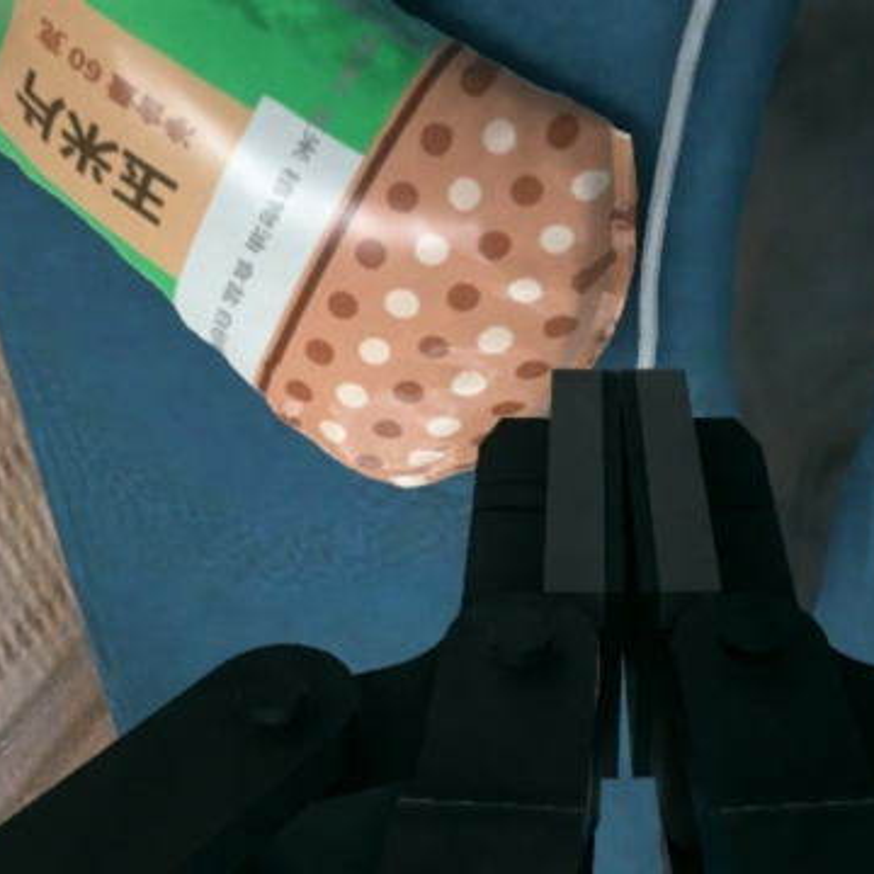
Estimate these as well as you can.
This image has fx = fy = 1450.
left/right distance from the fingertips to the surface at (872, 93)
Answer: I'd say 6.0 cm to the right.
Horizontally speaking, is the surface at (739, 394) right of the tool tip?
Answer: Yes
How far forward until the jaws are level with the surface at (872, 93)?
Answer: The surface at (872, 93) is 17.2 cm ahead.
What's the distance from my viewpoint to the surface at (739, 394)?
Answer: I'd say 35.9 cm.
